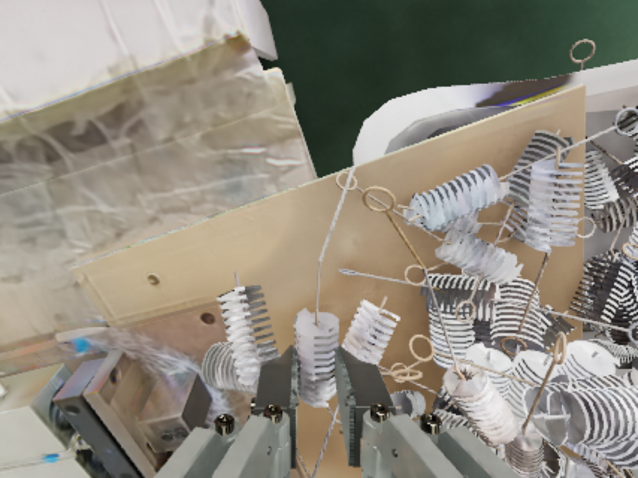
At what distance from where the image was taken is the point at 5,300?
0.242 metres

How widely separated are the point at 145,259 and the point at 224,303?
0.098 m

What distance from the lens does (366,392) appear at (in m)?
0.115

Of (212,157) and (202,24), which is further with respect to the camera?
(212,157)

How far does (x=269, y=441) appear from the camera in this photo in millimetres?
87

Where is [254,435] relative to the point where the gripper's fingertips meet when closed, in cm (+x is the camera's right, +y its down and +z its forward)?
(-1.3, -0.7, -8.6)

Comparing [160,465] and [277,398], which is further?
[160,465]

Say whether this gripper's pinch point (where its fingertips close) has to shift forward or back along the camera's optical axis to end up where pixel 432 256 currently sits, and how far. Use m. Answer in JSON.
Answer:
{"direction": "forward", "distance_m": 0.067}

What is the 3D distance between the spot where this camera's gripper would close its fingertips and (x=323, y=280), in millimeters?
76

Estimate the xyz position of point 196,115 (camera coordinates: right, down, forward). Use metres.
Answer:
(-0.066, -0.067, 0.190)

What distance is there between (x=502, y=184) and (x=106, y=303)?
0.253 metres

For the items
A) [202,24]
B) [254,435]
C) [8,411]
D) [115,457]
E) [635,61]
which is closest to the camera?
[254,435]

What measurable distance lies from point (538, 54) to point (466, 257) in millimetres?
845

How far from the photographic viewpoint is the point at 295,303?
0.810 feet

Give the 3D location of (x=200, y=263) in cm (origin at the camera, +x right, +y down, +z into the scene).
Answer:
(-7.8, 1.6, 23.1)

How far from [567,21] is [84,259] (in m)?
1.000

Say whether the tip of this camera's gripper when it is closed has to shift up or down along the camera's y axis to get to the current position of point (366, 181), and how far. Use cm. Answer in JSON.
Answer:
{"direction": "up", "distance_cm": 8.6}

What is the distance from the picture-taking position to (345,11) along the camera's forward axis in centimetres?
76.0

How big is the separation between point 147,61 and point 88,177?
0.272 ft

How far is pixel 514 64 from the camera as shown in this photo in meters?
0.819

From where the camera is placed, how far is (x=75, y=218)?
21.8 centimetres

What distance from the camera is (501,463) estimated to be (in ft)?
0.248

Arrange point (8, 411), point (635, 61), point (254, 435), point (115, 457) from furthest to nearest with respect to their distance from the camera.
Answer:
1. point (115, 457)
2. point (8, 411)
3. point (635, 61)
4. point (254, 435)

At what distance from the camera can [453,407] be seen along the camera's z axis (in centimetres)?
24.0

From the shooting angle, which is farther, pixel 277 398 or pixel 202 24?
pixel 202 24

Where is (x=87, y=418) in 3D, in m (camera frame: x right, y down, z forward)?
(-0.152, 0.118, 0.226)

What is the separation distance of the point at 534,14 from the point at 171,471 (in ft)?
3.292
